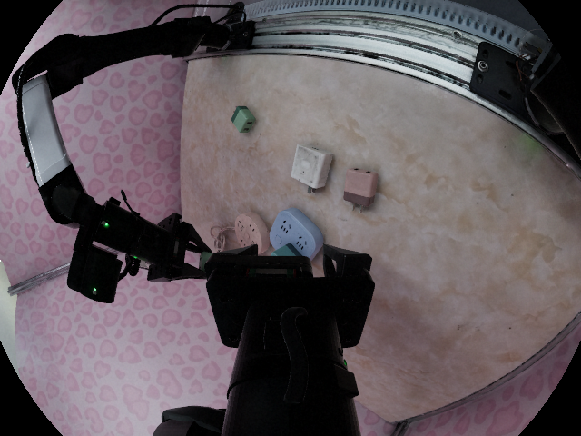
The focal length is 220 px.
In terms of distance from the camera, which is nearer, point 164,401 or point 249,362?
point 249,362

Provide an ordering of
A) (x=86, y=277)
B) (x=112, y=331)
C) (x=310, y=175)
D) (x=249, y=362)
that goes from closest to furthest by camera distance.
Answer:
(x=249, y=362) → (x=86, y=277) → (x=310, y=175) → (x=112, y=331)

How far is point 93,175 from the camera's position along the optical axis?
0.54 metres

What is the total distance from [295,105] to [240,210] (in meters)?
0.30

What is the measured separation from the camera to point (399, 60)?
0.685ft

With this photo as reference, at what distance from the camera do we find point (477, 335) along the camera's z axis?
0.21 m

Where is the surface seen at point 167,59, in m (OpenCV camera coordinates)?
(-0.427, -0.550, 0.526)

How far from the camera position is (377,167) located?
27.9cm

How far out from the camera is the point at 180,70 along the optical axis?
1.920 feet

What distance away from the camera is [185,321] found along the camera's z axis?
607mm

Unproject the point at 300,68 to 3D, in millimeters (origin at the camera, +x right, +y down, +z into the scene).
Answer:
(18, -250, 305)

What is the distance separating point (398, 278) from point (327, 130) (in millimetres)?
254

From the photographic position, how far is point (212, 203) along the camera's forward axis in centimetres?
63.1

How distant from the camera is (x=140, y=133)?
61.5 cm

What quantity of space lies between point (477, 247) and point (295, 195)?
312 millimetres

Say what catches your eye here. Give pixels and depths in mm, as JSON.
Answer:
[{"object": "white plug", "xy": [308, 162], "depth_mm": 317}, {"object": "blue square power strip", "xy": [284, 232], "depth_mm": 398}, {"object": "pink plug", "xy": [365, 189], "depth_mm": 273}, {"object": "green plug", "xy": [244, 117], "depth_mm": 391}]

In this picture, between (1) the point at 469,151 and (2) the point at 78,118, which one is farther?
(2) the point at 78,118

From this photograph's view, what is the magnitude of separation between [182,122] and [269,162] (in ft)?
1.54
